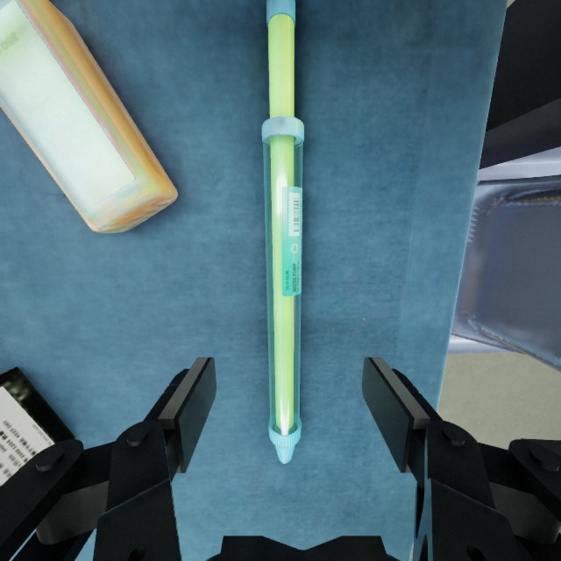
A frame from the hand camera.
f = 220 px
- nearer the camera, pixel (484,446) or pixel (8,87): pixel (484,446)
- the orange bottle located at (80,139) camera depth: 5.4 inches
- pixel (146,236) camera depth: 7.5 inches
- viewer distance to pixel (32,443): 8.2 inches
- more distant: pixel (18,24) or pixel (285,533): pixel (285,533)
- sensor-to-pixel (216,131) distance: 6.8 inches
